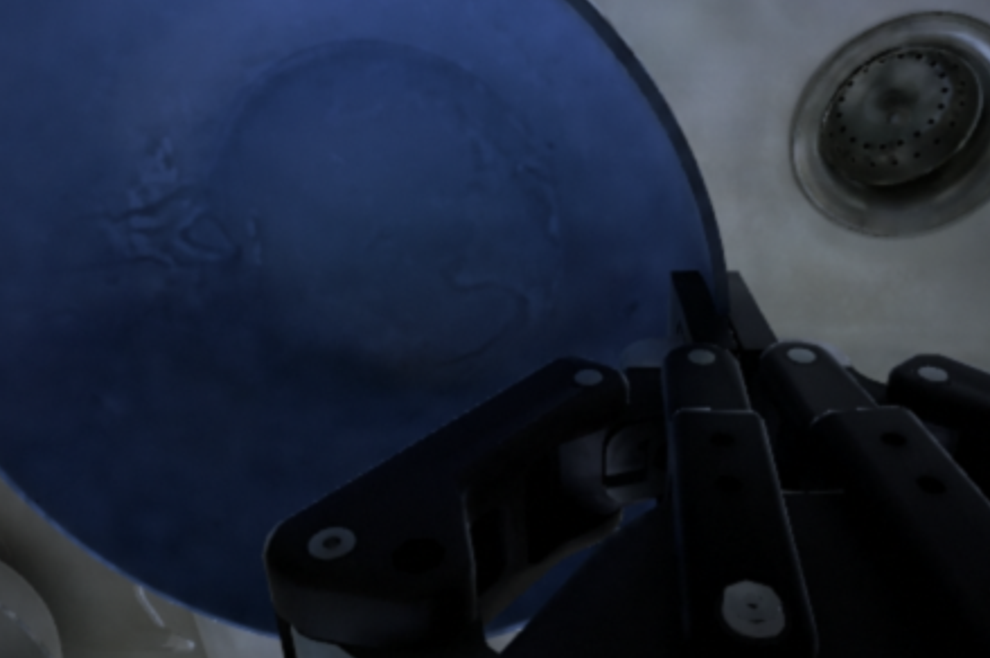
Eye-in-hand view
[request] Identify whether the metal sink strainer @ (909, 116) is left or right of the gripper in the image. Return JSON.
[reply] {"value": "right"}
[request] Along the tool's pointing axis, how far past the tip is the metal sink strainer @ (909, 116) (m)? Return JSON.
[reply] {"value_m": 0.274}
